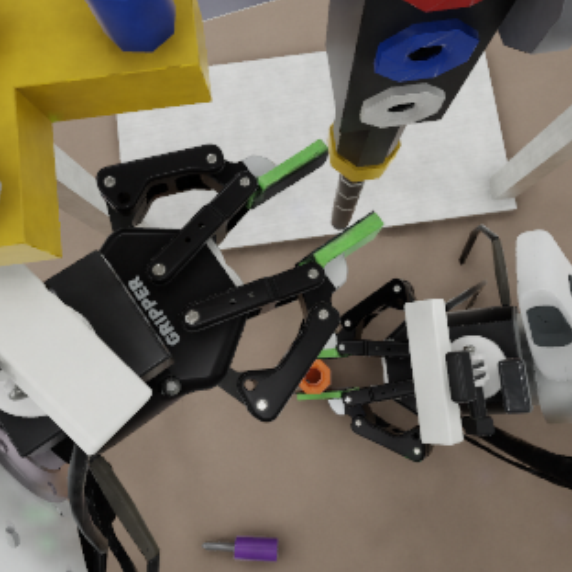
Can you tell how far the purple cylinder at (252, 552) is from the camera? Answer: Approximately 47.4cm.
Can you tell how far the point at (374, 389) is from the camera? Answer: Approximately 44.0cm.
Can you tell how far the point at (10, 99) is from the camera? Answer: Approximately 13.1cm.
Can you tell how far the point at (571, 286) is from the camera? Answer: Approximately 35.5cm.
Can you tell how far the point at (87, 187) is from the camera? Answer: Approximately 35.4cm.
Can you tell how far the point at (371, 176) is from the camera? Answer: Approximately 23.5cm.
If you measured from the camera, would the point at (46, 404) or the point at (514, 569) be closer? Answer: The point at (46, 404).
